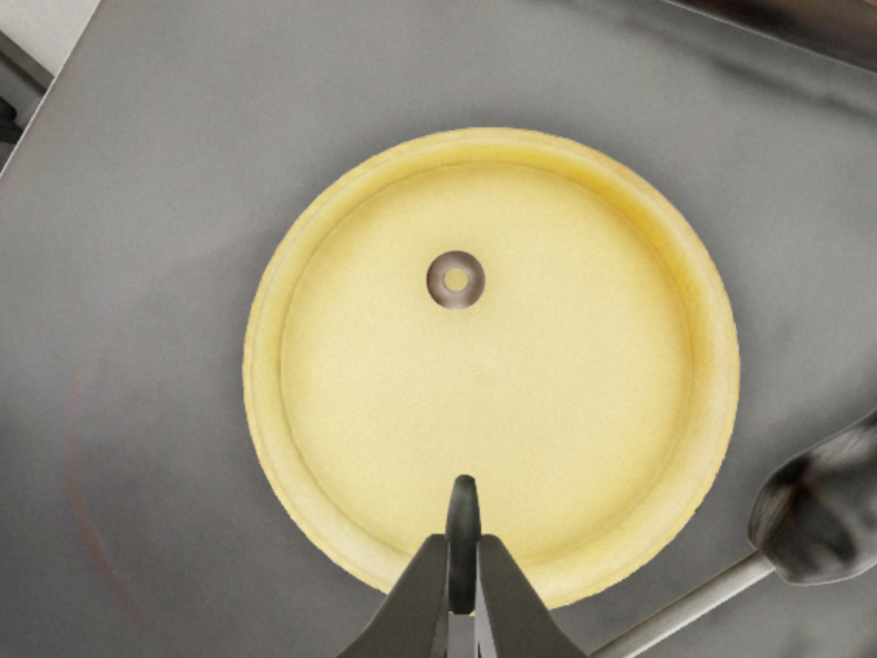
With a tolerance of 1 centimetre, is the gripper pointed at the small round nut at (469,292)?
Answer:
no
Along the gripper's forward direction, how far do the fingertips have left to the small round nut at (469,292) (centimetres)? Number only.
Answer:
4.9
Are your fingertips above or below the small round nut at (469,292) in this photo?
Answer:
below
